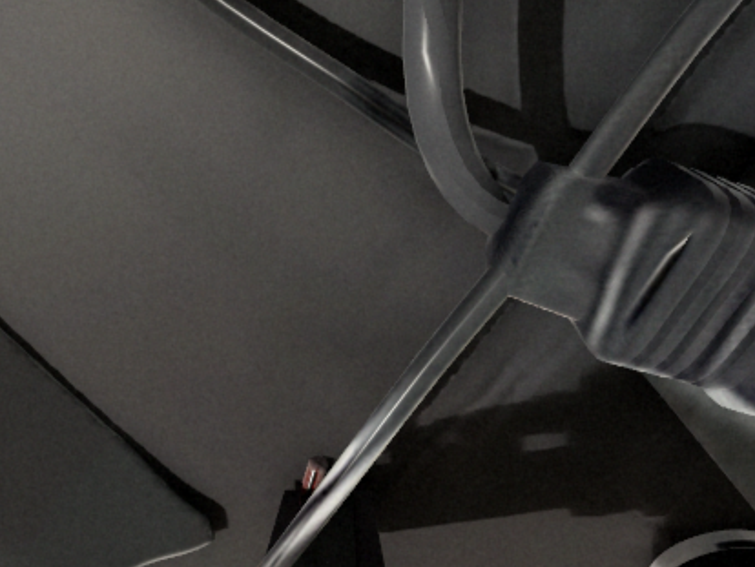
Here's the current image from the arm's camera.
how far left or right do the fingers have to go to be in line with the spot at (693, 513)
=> right: 10.0 cm
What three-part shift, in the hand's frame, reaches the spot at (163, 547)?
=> left: 4.6 cm, down: 1.1 cm and forward: 0.9 cm
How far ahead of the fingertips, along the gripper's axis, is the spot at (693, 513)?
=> 0.9 cm
